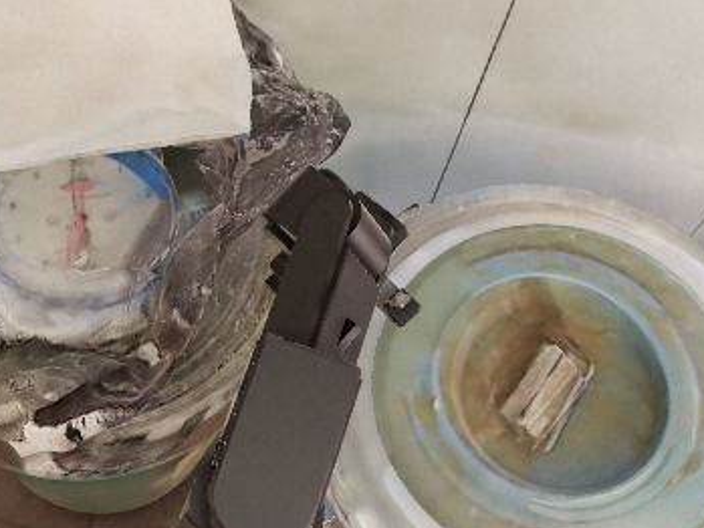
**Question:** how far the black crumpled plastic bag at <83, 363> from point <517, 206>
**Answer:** 47 cm.

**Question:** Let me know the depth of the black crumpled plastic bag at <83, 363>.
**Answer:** 149 cm.

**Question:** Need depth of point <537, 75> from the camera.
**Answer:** 162 cm.

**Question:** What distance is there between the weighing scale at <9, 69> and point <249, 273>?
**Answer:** 36 cm.

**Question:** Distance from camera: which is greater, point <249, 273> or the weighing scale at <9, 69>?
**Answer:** Point <249, 273>.

